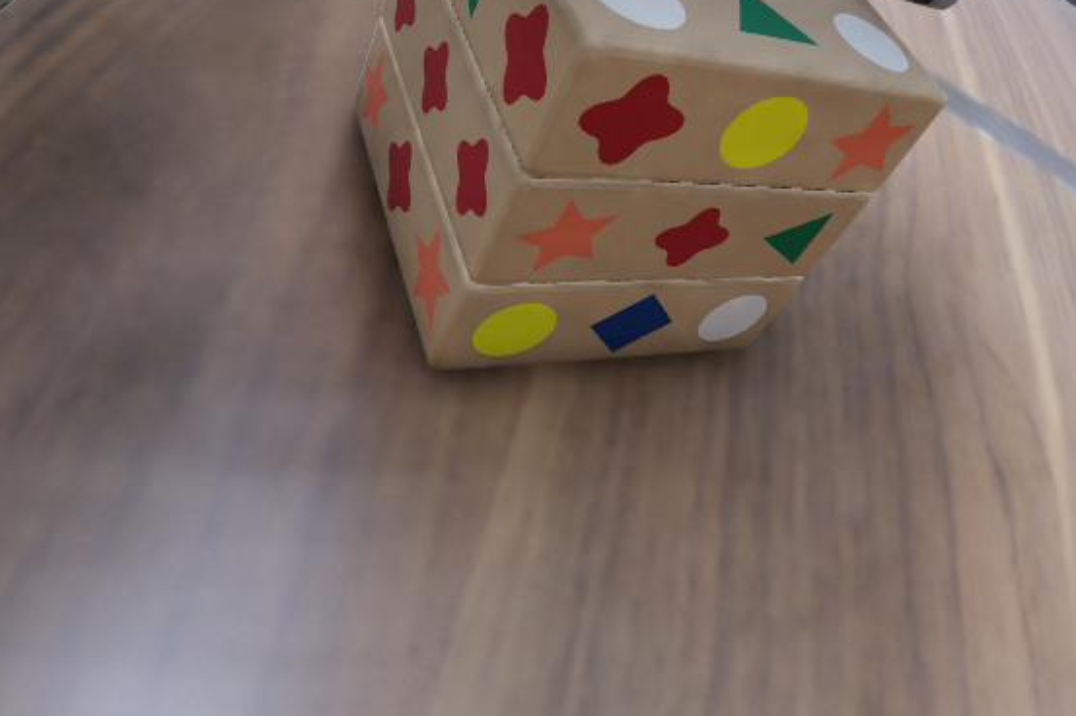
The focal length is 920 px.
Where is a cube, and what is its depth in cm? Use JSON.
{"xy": [656, 160], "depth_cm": 10.2}
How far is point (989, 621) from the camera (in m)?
0.130
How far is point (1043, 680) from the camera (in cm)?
12.6
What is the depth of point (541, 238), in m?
0.106
